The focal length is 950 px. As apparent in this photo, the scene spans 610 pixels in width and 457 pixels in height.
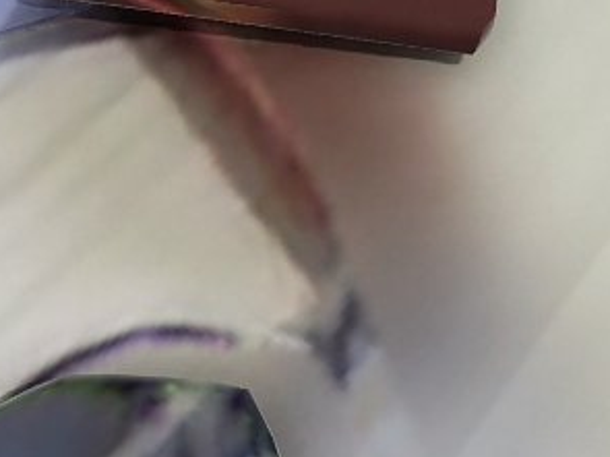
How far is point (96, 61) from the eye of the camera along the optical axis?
148 millimetres

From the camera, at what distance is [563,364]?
13.1 cm

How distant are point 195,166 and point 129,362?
0.102ft

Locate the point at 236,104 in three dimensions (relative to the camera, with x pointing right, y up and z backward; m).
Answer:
(-0.011, 0.019, -0.145)

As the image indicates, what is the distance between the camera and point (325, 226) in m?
0.138

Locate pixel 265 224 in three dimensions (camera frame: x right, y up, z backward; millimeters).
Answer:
(-6, 1, -138)

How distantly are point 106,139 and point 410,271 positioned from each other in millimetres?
50

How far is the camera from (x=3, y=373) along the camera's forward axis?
130 millimetres

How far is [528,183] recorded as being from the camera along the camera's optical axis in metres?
0.141

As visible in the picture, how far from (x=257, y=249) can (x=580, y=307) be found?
4.6 centimetres

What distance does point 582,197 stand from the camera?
14.0 cm

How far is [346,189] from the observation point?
0.140m

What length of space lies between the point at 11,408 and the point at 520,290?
7.0 cm

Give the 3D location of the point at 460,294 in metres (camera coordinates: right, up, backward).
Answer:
(0.022, -0.009, -0.134)

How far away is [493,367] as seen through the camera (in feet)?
0.429

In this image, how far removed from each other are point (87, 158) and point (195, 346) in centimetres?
3.4

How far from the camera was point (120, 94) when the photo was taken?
14.6cm
